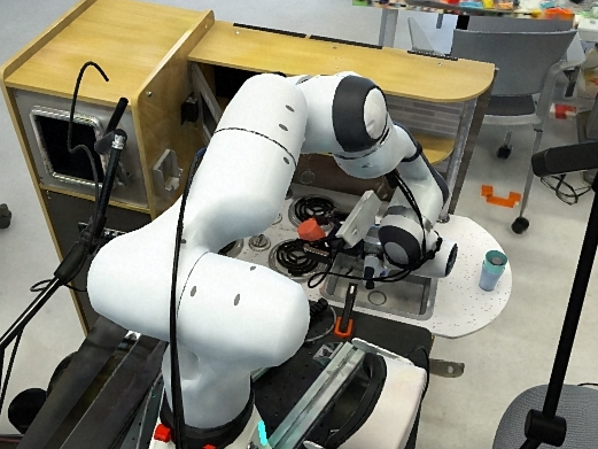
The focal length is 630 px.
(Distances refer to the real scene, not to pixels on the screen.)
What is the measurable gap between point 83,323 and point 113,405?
2.364 ft

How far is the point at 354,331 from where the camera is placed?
3.800 feet

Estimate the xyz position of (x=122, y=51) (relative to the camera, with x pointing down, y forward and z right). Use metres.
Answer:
(-0.350, 1.277, -0.356)

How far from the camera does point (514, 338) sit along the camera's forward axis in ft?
6.639

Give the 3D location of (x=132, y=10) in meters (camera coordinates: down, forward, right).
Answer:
(-0.473, 1.401, -0.368)

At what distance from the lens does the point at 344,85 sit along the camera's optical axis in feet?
2.695

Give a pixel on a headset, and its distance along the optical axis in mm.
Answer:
(372, 432), 857 mm

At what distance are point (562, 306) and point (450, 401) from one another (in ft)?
1.890

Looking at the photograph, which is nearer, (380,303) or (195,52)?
(195,52)

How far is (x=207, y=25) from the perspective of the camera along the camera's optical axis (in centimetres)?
137.9

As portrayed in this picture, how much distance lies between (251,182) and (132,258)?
0.510 ft

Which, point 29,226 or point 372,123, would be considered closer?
point 372,123

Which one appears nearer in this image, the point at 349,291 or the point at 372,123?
the point at 372,123

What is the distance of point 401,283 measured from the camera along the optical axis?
152.5 cm

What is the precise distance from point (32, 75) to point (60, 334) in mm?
1031

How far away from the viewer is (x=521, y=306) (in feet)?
6.955

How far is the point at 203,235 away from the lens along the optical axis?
0.713 metres

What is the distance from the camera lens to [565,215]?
8.050ft
